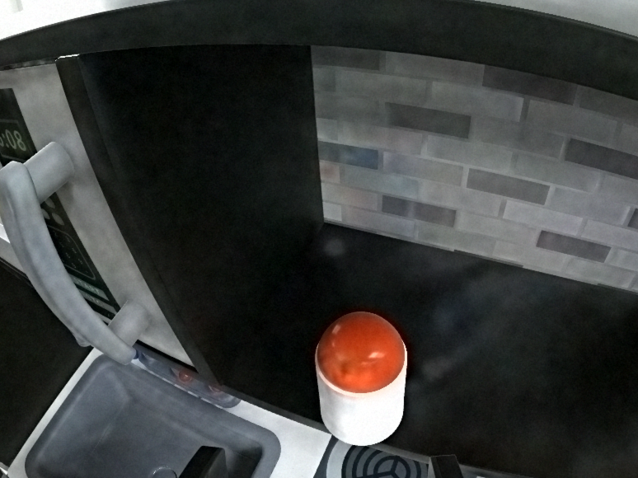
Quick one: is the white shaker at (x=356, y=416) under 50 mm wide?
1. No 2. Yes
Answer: 2. Yes
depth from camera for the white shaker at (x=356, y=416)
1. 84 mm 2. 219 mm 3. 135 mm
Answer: 3. 135 mm
